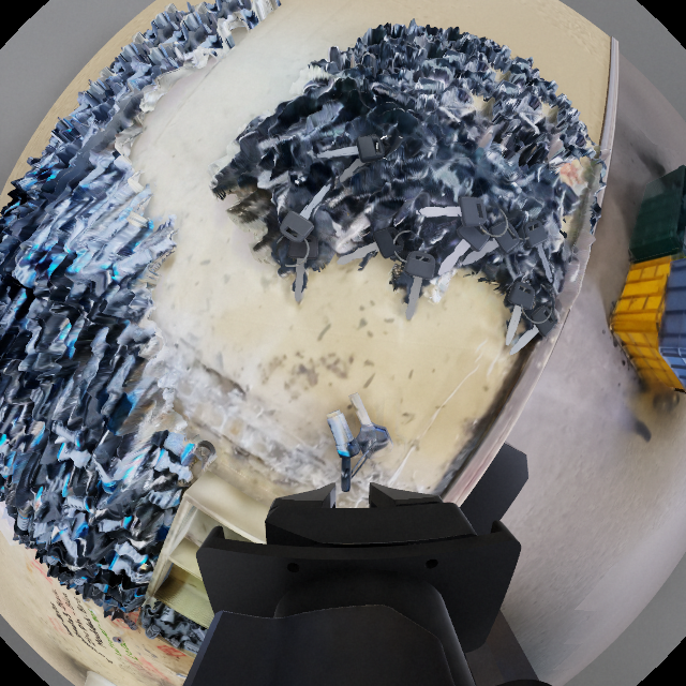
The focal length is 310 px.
Work out where to send the fingers, relative to themselves, to reach the spot at pixel [478, 93]. Measure in millimetres. Reply in plain English.
Answer: Your fingertips get to the spot at pixel [478, 93] if you move the hand 117 millimeters to the right, 317 millimeters up and 32 millimeters forward.
Compute the lateral displacement of the spot at pixel [538, 258] from the center of the fingertips. Measure in millimetres. Reply in plain English.
Answer: The lateral move that lines the hand up with the spot at pixel [538, 258] is 143 millimeters to the right.
The gripper must shift which way to line up with the spot at pixel [500, 173], left or right? Reply in plain English.
Answer: Relative to the gripper, the spot at pixel [500, 173] is on the right.
What's the forward offset of the spot at pixel [500, 173] from the fingertips along the tool axis? Measure in millimetres. Reply in plain English.
Answer: Along the tool axis, the spot at pixel [500, 173] sits beyond the tool tip by 18 millimeters.
